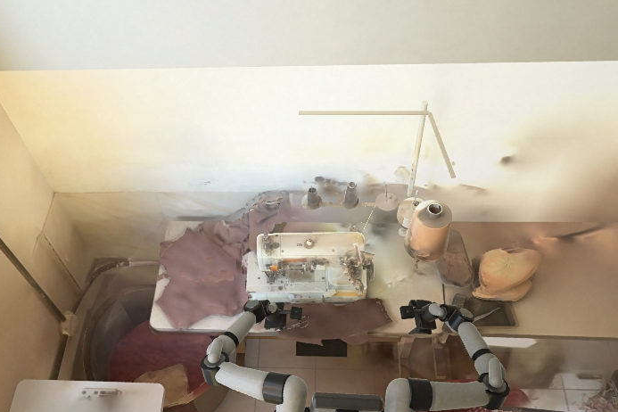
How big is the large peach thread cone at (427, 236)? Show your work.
Physical span ≈ 23.5 cm
Edge pixels: (419, 260), (441, 201)
Apparent span = √((441 - 419)² + (260 - 201)²) = 63 px
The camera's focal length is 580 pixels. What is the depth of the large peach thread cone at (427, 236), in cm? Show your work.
Depth = focal length · physical span / apparent span = 580 · 23.5 / 63 = 216.3 cm
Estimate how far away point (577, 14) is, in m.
1.686
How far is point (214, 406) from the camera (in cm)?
288.3
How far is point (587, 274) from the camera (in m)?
2.314
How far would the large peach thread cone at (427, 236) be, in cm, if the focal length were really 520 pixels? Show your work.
Depth = focal length · physical span / apparent span = 520 · 23.5 / 63 = 194.0 cm
